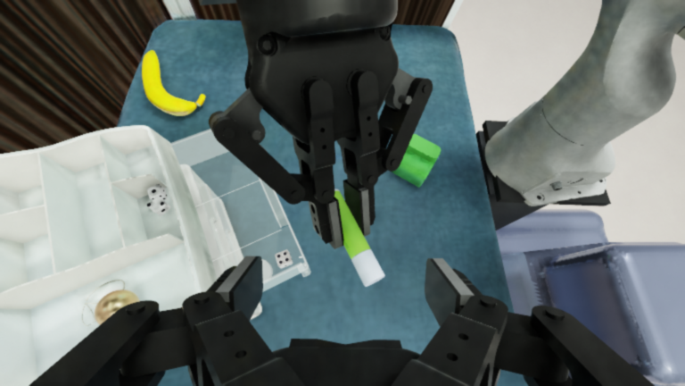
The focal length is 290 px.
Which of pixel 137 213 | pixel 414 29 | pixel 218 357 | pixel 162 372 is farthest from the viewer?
pixel 414 29

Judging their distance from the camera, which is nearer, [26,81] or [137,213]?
[137,213]

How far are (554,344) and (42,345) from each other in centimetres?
37.5

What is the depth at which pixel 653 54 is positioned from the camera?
0.324 metres

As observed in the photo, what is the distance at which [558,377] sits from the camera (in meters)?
0.089

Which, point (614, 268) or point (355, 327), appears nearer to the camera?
point (355, 327)

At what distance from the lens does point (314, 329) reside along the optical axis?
43.9 cm

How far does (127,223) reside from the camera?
26.8cm

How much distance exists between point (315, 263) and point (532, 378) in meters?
0.402

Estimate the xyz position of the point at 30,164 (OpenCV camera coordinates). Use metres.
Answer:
(-0.304, -0.027, 0.283)

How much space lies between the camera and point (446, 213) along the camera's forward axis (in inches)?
20.45

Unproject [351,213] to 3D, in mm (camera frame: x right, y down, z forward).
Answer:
(7, 15, 201)

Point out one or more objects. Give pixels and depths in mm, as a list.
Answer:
- yellow banana (162,98): 547 mm

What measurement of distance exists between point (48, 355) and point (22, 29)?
21.46 inches

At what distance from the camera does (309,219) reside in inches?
19.86

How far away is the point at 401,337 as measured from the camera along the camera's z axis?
440mm

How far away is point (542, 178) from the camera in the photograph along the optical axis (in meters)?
0.476

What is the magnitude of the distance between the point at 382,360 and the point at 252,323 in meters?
0.422
